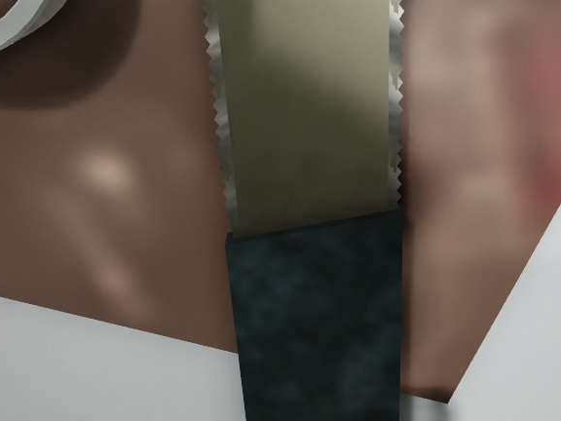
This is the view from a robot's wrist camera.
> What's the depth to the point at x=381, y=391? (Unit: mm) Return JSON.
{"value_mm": 83}
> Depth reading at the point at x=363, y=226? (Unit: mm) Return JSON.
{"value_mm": 72}
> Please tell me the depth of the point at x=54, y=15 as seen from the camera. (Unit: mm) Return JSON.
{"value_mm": 66}
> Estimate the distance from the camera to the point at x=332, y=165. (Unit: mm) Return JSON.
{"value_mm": 71}
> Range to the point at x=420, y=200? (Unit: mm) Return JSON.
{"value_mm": 76}
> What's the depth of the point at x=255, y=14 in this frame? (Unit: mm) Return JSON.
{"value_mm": 64}
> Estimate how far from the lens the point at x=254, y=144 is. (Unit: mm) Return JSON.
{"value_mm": 70}
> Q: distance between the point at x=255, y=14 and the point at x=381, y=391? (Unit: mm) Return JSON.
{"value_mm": 48}
